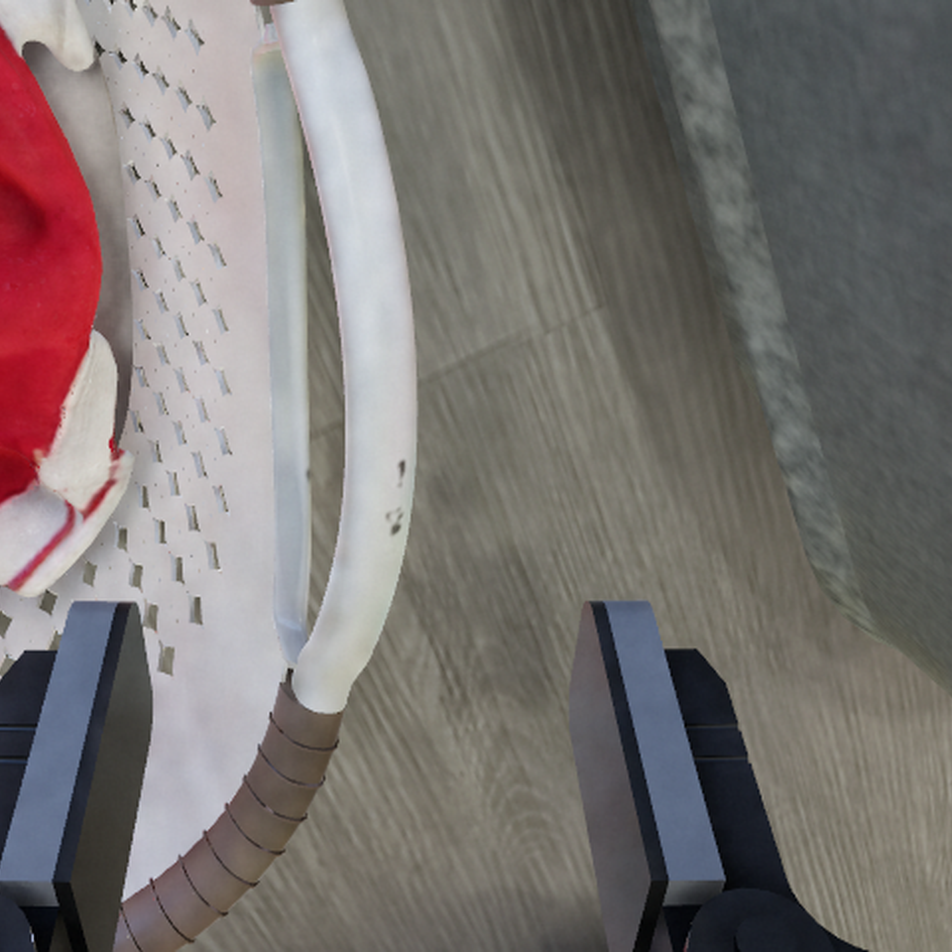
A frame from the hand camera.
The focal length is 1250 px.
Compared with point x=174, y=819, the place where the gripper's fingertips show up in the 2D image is higher.
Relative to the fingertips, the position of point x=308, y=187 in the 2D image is higher.
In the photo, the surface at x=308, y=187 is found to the left of the gripper.
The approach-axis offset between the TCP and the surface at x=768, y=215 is 4.0 inches.
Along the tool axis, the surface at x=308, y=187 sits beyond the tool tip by 8.0 inches.
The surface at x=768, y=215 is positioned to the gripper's right.
